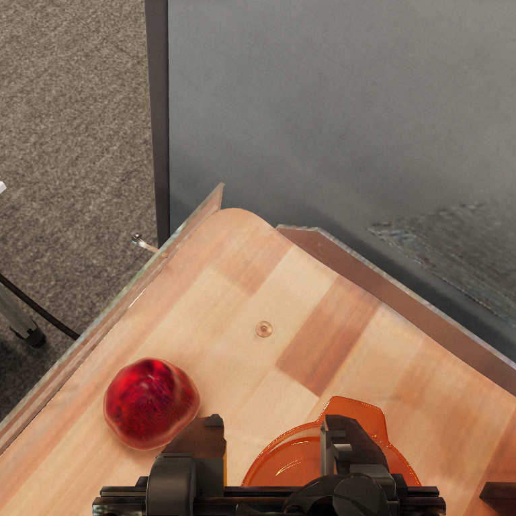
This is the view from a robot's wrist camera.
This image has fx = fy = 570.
<question>how far till the fingertips are even with pixel (365, 361)
[inches]</question>
<answer>About 4 in</answer>
<question>how far till the fingertips are even with pixel (60, 495)
[inches]</question>
<answer>About 2 in</answer>
<question>how far till the fingertips are even with pixel (424, 440)
[inches]</question>
<answer>About 3 in</answer>
<question>I need to center on pixel (60, 495). Shift left or right?</question>
<answer>Left</answer>
<question>If I wanted my jaws lined up with pixel (365, 361), how far would I slide sideways? [inches]</question>
<answer>Right by 2 in</answer>
<question>What's the left-right separation from the fingertips to pixel (424, 440)? [inches]</question>
<answer>Right by 3 in</answer>
